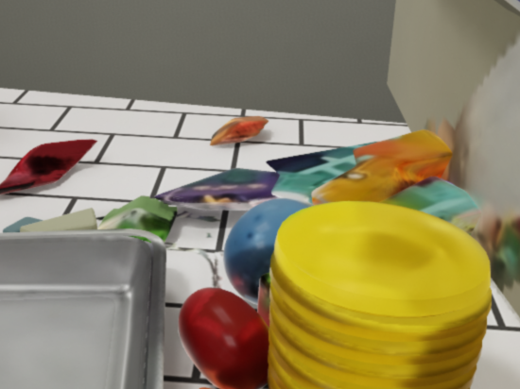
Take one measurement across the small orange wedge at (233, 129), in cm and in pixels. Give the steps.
Actual span ≈ 4.8 cm
Opposite edges: (212, 134), (265, 124)
Span in the image = √((265 − 212)² + (134 − 124)²) = 54 px
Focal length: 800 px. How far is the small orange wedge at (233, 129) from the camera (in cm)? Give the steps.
Distance = focal length × actual span ÷ span in the image = 800 × 4.8 ÷ 54 = 71.1 cm
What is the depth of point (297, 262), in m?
0.329
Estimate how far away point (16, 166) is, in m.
0.616
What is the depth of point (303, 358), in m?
0.332
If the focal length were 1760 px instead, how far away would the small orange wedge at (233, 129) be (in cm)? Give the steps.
Distance = focal length × actual span ÷ span in the image = 1760 × 4.8 ÷ 54 = 156.4 cm
